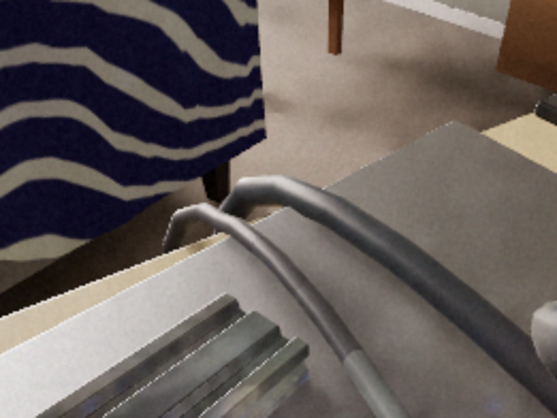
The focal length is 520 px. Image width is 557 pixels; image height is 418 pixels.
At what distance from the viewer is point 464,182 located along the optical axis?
285 mm

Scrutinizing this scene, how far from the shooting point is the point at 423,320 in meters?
0.200

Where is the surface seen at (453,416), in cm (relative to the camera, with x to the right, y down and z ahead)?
(5.9, 7.0, 16.2)

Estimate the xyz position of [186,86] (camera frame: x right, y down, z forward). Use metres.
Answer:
(-0.135, -0.227, 1.173)

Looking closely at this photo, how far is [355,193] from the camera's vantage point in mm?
277

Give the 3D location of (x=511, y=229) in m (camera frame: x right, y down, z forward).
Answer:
(0.121, 0.009, 0.248)

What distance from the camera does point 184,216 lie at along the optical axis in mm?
279

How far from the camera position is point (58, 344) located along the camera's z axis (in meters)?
0.203

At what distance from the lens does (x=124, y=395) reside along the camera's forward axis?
167 millimetres

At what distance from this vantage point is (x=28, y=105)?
0.950 meters

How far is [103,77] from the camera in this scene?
3.355 feet

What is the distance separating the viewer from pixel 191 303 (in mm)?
216
